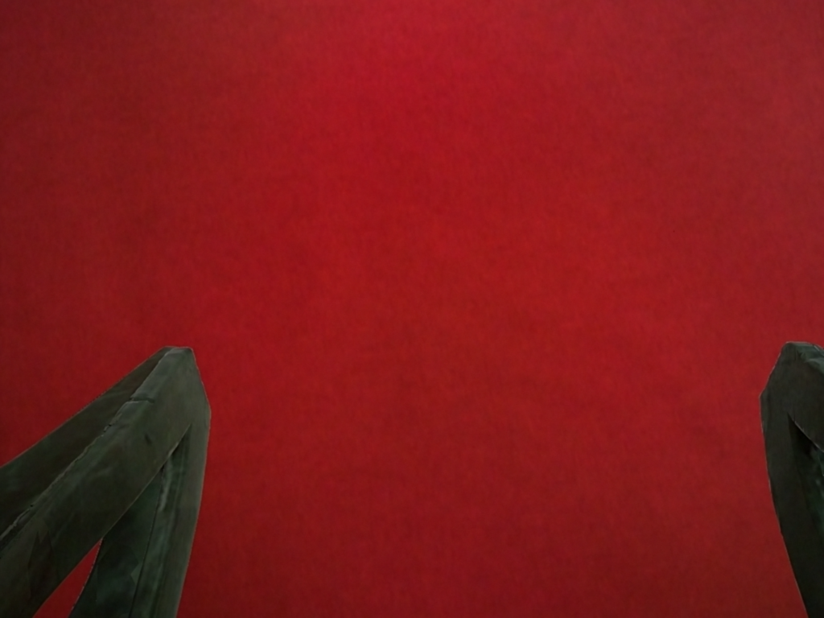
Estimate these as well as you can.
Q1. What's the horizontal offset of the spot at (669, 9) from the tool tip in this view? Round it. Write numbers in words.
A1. Right by eleven centimetres.

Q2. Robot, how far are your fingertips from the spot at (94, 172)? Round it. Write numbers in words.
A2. Twenty-seven centimetres.

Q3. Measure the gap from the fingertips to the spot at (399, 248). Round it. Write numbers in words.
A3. Twenty-one centimetres.

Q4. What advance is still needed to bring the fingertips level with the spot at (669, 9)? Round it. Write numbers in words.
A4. Twenty-seven centimetres.

